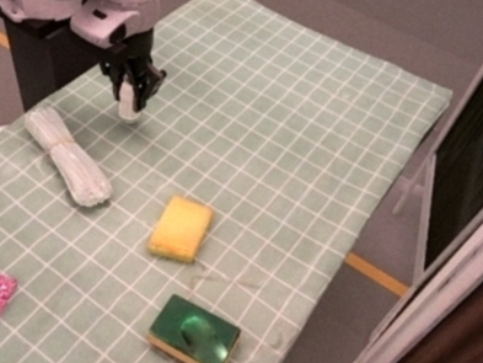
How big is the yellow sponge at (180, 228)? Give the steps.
Physical size ≈ 9.8 cm
Edge pixels: (167, 257), (193, 201)
Size in pixels = √((193 − 167)² + (257 − 201)²) = 62 px
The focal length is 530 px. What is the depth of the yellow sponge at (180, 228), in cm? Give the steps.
Distance = focal length × physical size / size in pixels = 530 × 9.8 / 62 = 83.8 cm
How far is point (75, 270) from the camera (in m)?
0.75
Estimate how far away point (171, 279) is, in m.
0.76
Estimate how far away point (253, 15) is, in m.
1.20
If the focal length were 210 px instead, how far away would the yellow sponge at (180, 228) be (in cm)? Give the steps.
Distance = focal length × physical size / size in pixels = 210 × 9.8 / 62 = 33.2 cm
